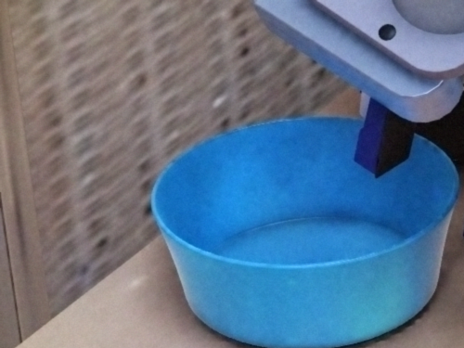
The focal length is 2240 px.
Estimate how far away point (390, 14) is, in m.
0.739
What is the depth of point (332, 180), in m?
0.915
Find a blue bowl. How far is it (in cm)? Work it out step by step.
Position in the image: (259, 212)
Opposite edges: (162, 234), (446, 234)
Size in the image = 446 - 162 = 284 px
Real size: about 10.6 cm
Distance from the camera = focal length * real size / size in the image = 2240 * 10.6 / 284 = 83.6 cm
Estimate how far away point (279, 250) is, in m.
0.902
